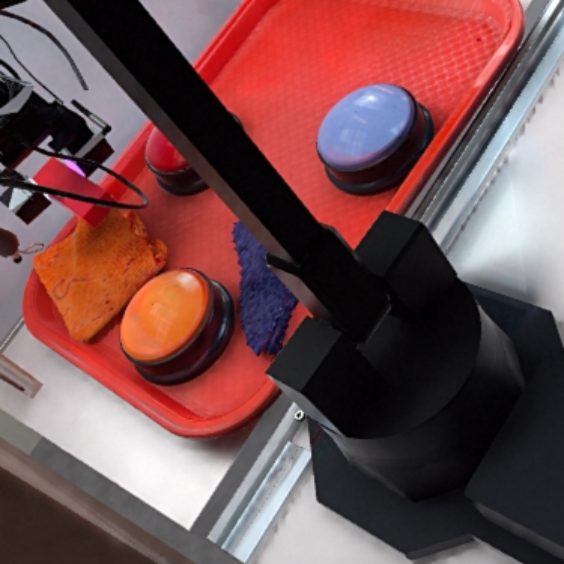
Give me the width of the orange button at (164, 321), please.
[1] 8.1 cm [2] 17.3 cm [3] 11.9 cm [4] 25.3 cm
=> 1
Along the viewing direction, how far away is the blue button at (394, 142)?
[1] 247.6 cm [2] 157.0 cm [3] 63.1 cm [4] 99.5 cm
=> 3
